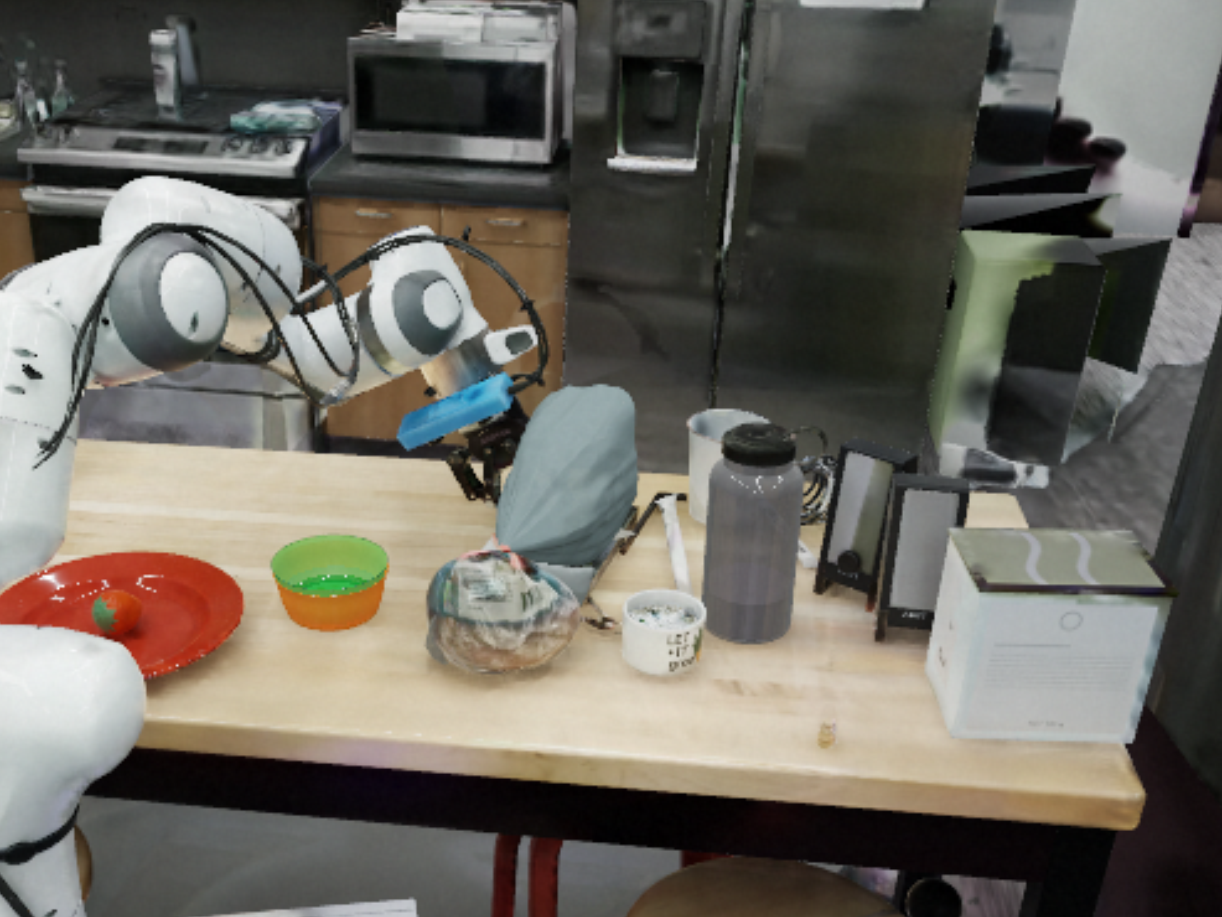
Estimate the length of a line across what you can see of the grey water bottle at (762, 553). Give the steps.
True size: about 9.1 cm
Edge pixels: (704, 548), (797, 557)
Apparent size = sqrt((797 - 704)^2 + (557 - 548)^2) = 93 px
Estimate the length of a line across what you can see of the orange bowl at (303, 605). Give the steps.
True size: about 9.8 cm
Edge pixels: (285, 609), (381, 594)
Apparent size = sqrt((381 - 285)^2 + (609 - 594)^2) = 97 px
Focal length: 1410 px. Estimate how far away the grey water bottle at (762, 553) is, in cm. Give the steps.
Depth = focal length * true size / apparent size = 1410 * 9.1 / 93 = 138.0 cm
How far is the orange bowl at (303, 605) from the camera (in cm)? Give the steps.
Depth = focal length * true size / apparent size = 1410 * 9.8 / 97 = 142.5 cm
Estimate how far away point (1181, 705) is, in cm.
173.5
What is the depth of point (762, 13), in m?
3.02
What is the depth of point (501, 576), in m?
1.30
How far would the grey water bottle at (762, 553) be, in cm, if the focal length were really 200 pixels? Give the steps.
Depth = focal length * true size / apparent size = 200 * 9.1 / 93 = 19.6 cm
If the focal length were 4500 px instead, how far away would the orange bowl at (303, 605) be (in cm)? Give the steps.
Depth = focal length * true size / apparent size = 4500 * 9.8 / 97 = 454.6 cm
